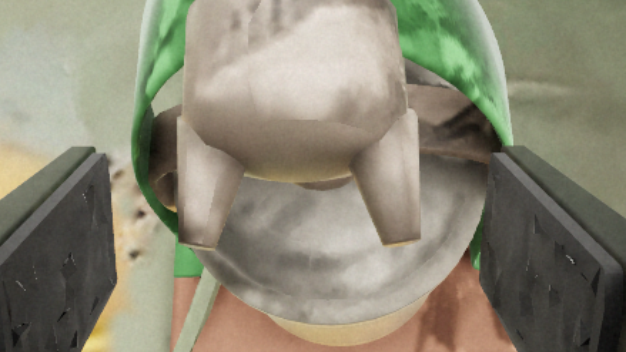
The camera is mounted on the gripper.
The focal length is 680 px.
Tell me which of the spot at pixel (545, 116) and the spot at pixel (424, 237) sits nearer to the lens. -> the spot at pixel (424, 237)
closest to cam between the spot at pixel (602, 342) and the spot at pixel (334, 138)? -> the spot at pixel (602, 342)
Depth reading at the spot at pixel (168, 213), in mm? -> approx. 237 mm
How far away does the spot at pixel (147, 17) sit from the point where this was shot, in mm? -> approx. 139 mm
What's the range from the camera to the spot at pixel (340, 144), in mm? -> approx. 104 mm
